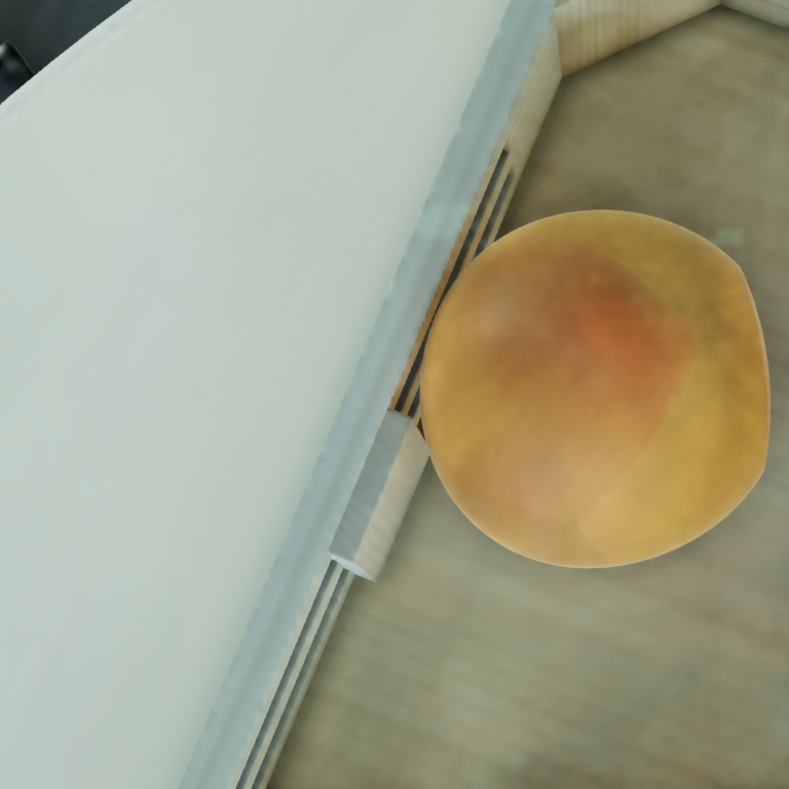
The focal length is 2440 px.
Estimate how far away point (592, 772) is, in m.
0.512
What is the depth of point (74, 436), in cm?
53.9
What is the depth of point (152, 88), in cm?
54.9
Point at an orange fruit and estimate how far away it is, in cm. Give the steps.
Location: (653, 439)
Edge pixels: (595, 209), (595, 568)
Size in pixels = 568 - 209 = 359 px
Real size ≈ 7.0 cm
Distance = focal length × real size / size in pixels = 2440 × 7.0 / 359 = 47.6 cm
